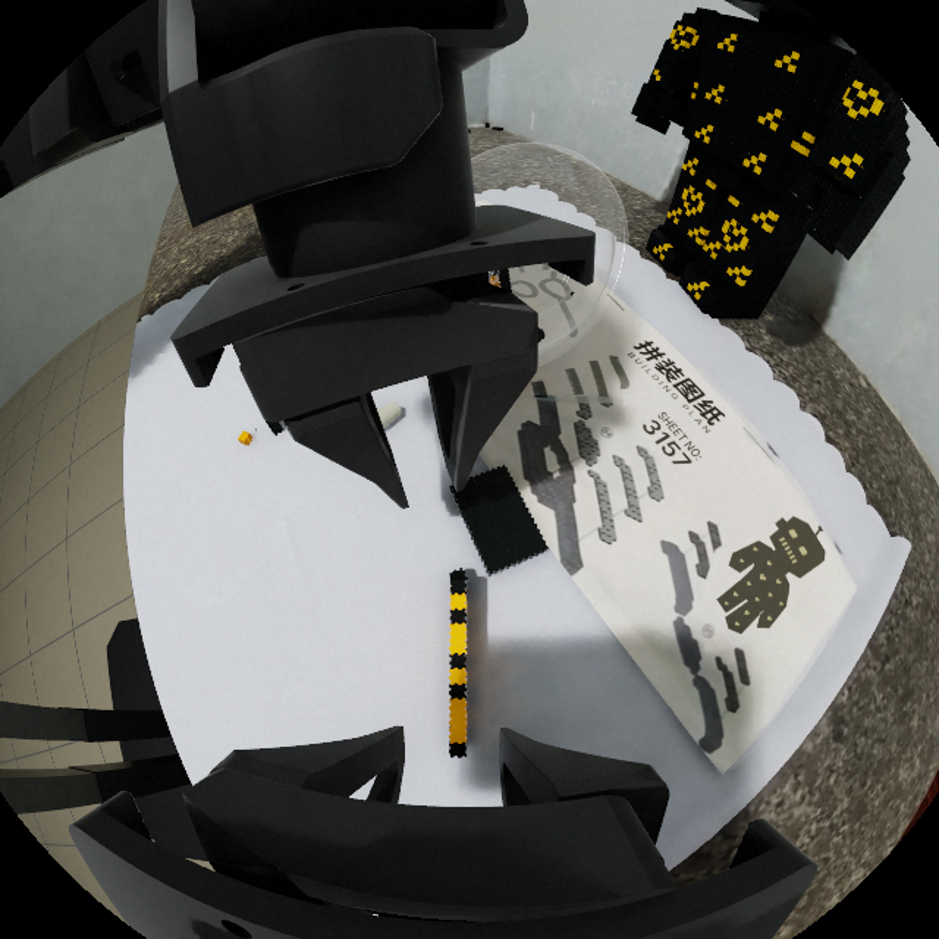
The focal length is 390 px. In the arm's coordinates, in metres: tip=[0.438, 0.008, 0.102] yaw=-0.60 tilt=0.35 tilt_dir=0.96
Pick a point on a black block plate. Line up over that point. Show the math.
Black block plate: at (486, 501)
Where the gripper would land: (454, 733)
Gap right in the image ~ 0.014 m
Gap up in the image ~ 0.110 m
Image right, in the arm's axes = (cos(yaw), sin(yaw)) = (cos(-0.60), sin(-0.60)) = (0.825, -0.565)
Image up, in the arm's axes = (-sin(yaw), cos(yaw)) = (0.565, 0.825)
Move = gap right * image right + gap up * image up = 0.014 * (0.825, -0.565) + 0.110 * (0.565, 0.825) = (0.074, 0.083) m
Target = tip + move = (0.438, 0.008) + (0.074, 0.083) = (0.512, 0.091) m
Distance to move = sqrt(0.074**2 + 0.083**2) = 0.111 m
Lined up to begin with (within 0.02 m)? 0.111 >= 0.02, so no
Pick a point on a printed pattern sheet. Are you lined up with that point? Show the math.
Printed pattern sheet: at (630, 439)
Where the gripper would land: (454, 733)
Gap right in the image ~ 0.102 m
Gap up in the image ~ 0.151 m
Image right, in the arm's axes = (cos(yaw), sin(yaw)) = (cos(-0.60), sin(-0.60)) = (0.825, -0.565)
Image up, in the arm's axes = (-sin(yaw), cos(yaw)) = (0.565, 0.825)
Move = gap right * image right + gap up * image up = 0.102 * (0.825, -0.565) + 0.151 * (0.565, 0.825) = (0.169, 0.067) m
Target = tip + move = (0.438, 0.008) + (0.169, 0.067) = (0.607, 0.075) m
Distance to move = sqrt(0.169**2 + 0.067**2) = 0.182 m
Lined up (within 0.02 m)? 0.182 >= 0.02, so no
